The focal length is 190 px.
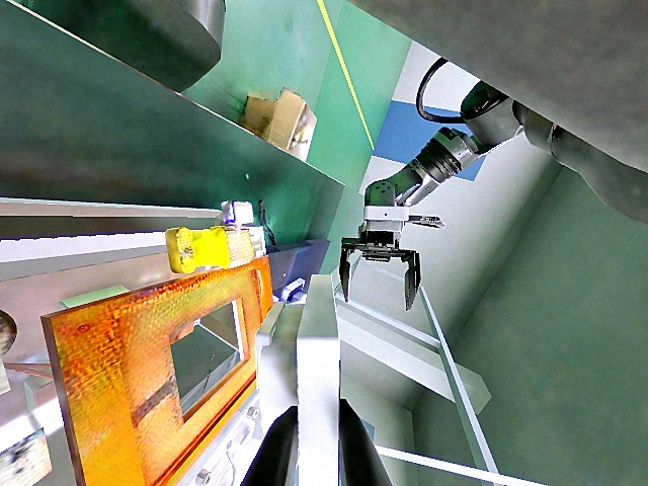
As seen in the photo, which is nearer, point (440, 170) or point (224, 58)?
point (440, 170)

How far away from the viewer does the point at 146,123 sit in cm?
13.5

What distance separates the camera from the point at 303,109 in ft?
3.728

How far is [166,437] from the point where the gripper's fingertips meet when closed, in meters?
0.086

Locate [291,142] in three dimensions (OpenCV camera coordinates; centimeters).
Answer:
(-20.2, -62.0, 116.2)

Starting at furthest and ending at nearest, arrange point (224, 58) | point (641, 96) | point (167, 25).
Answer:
point (224, 58) > point (167, 25) > point (641, 96)

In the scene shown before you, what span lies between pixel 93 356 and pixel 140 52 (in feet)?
0.809

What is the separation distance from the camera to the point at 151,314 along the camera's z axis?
97 mm

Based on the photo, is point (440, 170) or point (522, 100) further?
point (440, 170)

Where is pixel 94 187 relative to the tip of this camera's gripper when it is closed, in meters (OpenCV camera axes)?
(-0.149, -0.111, 0.036)

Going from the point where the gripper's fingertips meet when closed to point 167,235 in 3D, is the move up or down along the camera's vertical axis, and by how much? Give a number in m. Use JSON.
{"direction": "up", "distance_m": 0.079}

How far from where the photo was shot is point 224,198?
0.220 m

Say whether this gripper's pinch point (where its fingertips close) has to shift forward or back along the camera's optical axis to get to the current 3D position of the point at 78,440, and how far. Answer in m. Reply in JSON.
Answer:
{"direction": "back", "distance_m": 0.018}

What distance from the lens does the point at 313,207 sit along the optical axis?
0.469m

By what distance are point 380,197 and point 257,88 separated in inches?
45.42

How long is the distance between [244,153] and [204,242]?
0.507ft

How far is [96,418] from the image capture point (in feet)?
0.248

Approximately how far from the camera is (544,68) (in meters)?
0.047

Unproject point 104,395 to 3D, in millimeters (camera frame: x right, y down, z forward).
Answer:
(-91, 63, 78)

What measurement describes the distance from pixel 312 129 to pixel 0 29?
4.670 ft

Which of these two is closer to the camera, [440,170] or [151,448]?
[151,448]

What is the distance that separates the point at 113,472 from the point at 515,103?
398 mm

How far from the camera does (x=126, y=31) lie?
0.506ft

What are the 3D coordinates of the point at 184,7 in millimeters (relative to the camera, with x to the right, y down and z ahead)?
(-110, -187, 150)

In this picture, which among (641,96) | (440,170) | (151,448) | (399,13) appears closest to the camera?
(641,96)

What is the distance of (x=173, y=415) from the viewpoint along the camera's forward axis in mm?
104

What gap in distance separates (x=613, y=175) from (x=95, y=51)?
31.1cm
